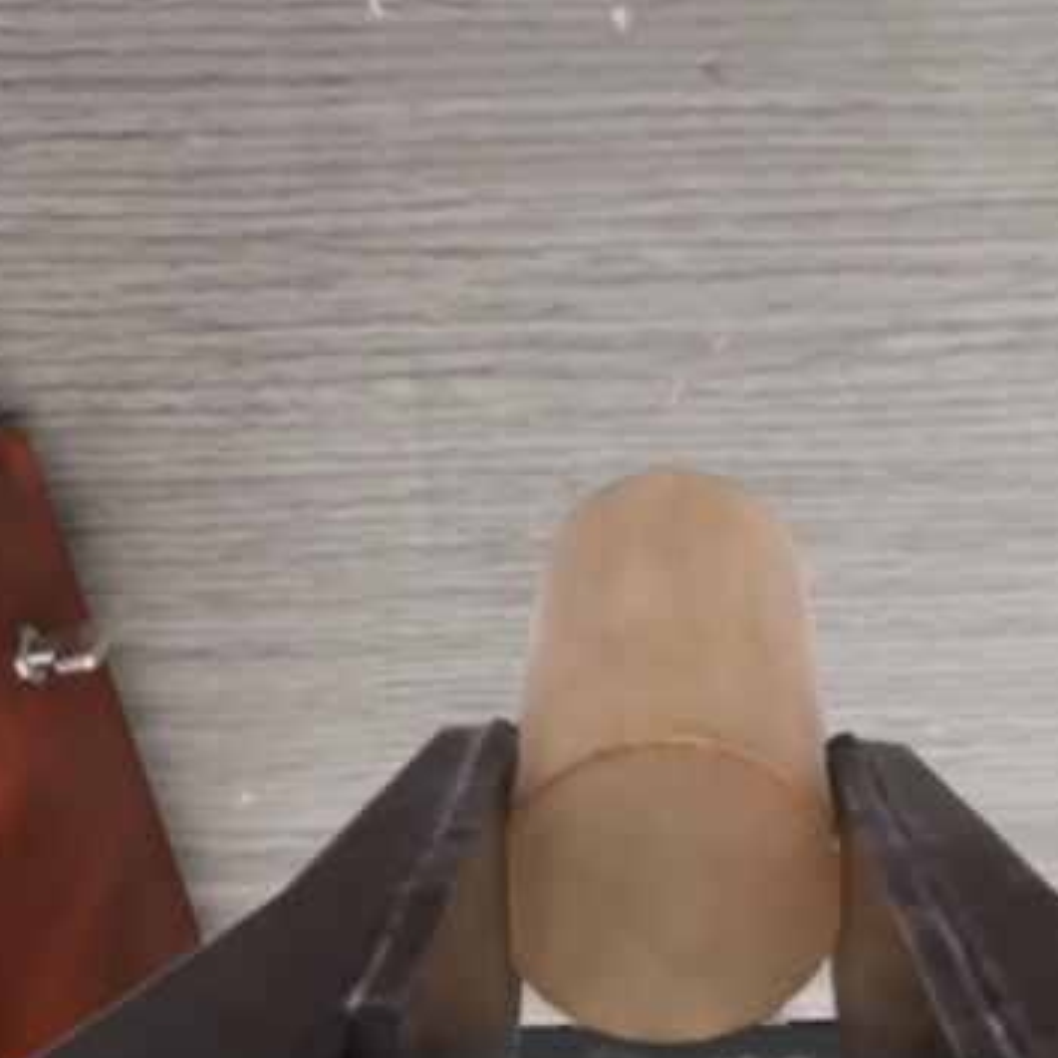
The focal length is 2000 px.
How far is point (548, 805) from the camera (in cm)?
13.1
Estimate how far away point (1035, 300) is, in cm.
30.4
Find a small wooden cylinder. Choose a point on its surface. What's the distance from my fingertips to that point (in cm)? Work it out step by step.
Where the fingertips would meet: at (666, 709), depth ≈ 14.1 cm
Small wooden cylinder: at (685, 724), depth ≈ 13.1 cm
Ahead = object depth - fingertip depth = 13.1 - 14.1 = -1.0 cm
Right of the fingertips ≈ 0.2 cm
Down from the fingertips ≈ 0.1 cm
Distance = sqrt(ahead^2 + right^2 + down^2) = sqrt((-1.0)^2 + 0.2^2 + 0.1^2) = 1.0 cm
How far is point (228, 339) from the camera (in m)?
0.302
